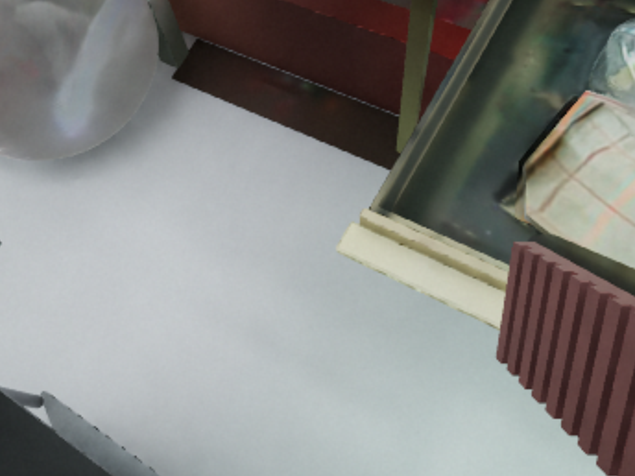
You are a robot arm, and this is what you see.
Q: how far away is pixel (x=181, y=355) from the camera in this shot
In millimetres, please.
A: 1002 millimetres
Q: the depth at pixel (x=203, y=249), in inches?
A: 42.2 inches
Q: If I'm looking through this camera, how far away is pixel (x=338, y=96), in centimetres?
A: 116.2 centimetres
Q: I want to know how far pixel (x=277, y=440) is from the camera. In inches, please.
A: 37.2 inches
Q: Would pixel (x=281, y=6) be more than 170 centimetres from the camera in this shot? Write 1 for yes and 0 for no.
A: 0
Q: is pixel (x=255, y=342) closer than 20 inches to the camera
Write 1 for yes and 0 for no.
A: 0
